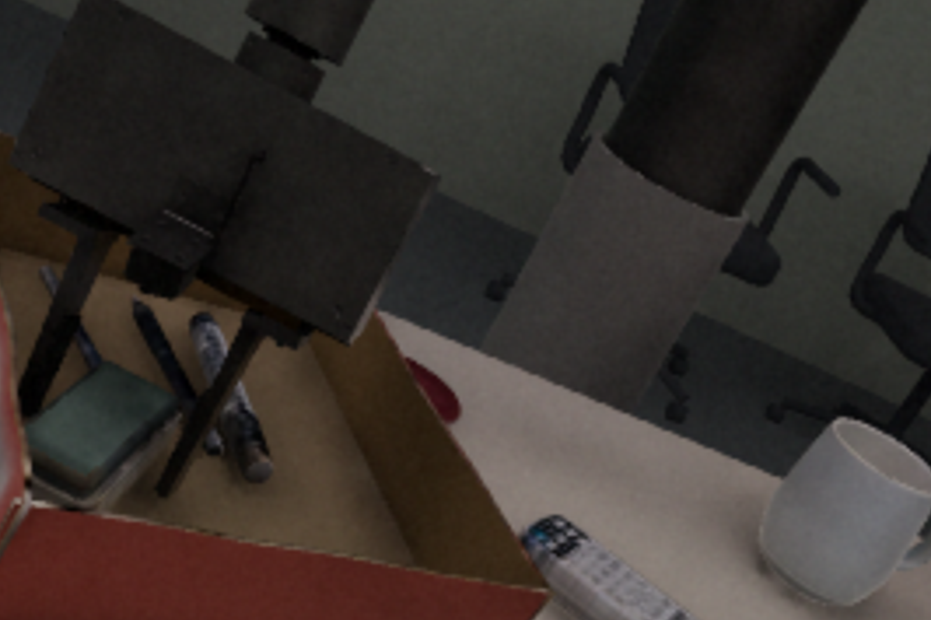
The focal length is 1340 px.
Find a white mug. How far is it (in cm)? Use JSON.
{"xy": [852, 537], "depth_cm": 84.6}
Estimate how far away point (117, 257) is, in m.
0.788
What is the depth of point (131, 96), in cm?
56.5
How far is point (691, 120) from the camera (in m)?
1.118
